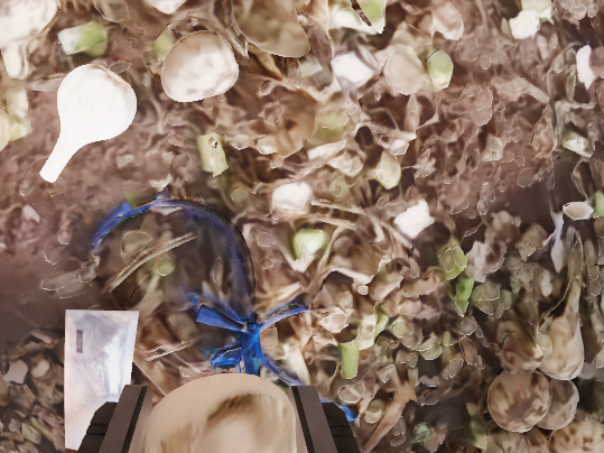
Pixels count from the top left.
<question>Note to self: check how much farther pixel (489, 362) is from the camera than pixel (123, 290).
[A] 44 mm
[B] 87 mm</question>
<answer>A</answer>
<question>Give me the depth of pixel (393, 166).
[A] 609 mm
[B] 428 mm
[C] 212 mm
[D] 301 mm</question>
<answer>D</answer>
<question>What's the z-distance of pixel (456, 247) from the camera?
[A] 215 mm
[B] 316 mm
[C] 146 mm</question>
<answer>B</answer>
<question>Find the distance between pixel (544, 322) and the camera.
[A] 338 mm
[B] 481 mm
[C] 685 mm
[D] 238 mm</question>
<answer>A</answer>
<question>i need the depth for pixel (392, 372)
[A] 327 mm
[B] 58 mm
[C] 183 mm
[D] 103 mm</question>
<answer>A</answer>
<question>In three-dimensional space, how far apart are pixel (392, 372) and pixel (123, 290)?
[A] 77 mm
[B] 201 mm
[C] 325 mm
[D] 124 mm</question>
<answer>B</answer>
